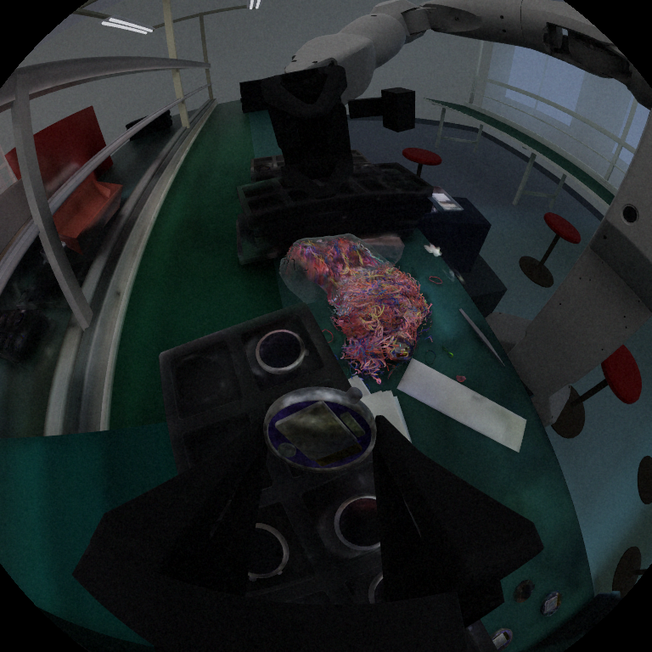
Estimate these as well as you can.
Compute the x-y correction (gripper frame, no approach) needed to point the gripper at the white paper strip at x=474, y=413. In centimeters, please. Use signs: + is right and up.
(22.4, -18.5)
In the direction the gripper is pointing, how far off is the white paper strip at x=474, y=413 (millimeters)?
202
